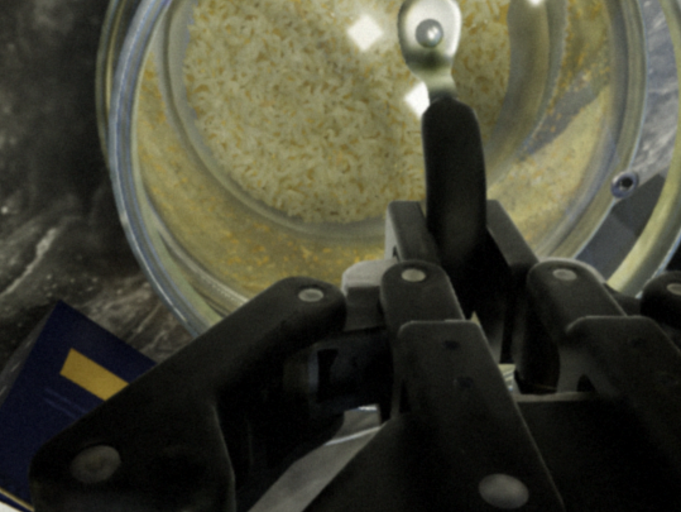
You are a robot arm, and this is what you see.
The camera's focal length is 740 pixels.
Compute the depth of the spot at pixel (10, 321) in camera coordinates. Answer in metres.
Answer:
0.376 m
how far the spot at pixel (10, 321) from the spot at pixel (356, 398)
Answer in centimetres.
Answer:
30.3 cm
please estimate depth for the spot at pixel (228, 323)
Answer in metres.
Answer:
0.111 m
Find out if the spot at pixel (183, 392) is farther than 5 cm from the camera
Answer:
yes
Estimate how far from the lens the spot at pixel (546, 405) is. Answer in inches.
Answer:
3.9 in
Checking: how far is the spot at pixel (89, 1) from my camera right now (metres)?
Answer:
0.309 m
